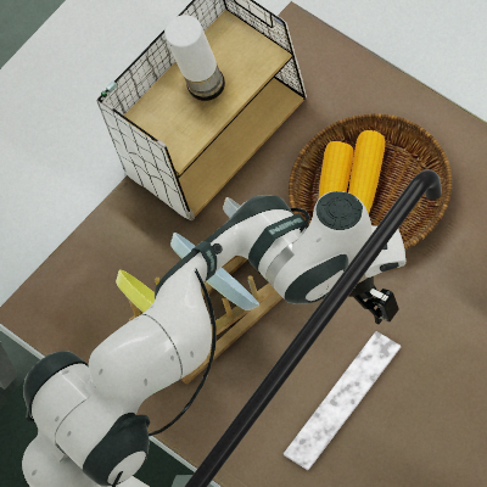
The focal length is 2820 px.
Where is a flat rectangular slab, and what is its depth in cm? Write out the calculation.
Location: (339, 406)
Edges: (295, 462), (389, 338)
Size in the image = sqrt((389 - 295)^2 + (462 - 338)^2) = 156 px
True size: about 26.7 cm
Distance from the camera = focal length * true size / size in the image = 2820 * 26.7 / 156 = 482.7 cm
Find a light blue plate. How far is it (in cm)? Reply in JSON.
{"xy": [233, 289], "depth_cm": 459.0}
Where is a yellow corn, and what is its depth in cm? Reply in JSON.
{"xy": [367, 149], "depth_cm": 483.6}
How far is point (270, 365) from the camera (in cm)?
473.1
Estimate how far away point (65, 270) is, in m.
4.85
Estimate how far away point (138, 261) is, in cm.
484.7
